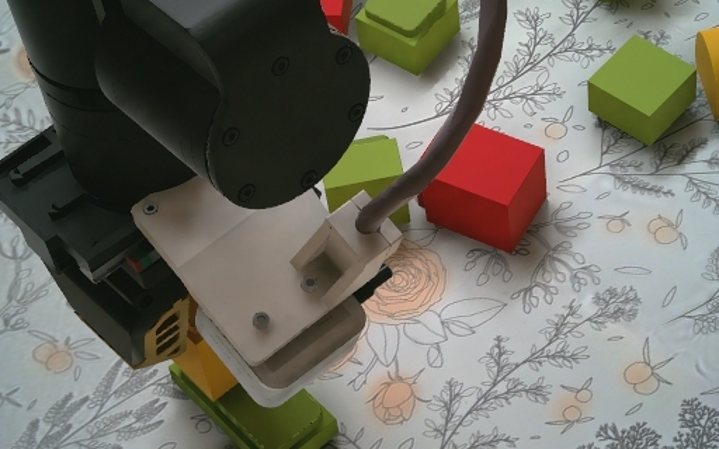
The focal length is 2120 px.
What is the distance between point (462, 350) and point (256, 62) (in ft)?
0.89

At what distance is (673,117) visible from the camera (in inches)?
33.93

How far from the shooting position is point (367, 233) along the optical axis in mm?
653

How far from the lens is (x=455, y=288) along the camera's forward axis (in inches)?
32.80

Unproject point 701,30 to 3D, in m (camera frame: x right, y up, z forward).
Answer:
(0.145, 0.083, 0.900)

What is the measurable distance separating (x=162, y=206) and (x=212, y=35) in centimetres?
13.0

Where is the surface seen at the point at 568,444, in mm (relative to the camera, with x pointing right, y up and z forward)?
(77, -81, 786)

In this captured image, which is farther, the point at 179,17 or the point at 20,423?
the point at 20,423

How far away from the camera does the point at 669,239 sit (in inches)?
32.93

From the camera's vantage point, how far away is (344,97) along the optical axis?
0.60m

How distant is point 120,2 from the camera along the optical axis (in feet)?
1.97

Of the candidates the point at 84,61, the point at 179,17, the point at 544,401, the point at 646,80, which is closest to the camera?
the point at 179,17

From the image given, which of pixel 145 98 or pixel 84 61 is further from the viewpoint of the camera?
pixel 84 61

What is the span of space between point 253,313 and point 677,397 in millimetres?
203

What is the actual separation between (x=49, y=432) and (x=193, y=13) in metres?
0.29

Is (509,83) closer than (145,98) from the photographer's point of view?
No

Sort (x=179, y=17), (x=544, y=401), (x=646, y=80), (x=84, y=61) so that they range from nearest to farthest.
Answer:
(x=179, y=17)
(x=84, y=61)
(x=544, y=401)
(x=646, y=80)

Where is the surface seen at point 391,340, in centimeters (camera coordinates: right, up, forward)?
(1.2, -4.5, 82.2)

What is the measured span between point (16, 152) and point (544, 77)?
26.5cm

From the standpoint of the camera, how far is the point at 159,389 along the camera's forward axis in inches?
32.26

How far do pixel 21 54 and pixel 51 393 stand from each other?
0.592 feet

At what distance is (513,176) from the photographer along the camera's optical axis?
0.82 meters

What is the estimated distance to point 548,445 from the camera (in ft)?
2.58
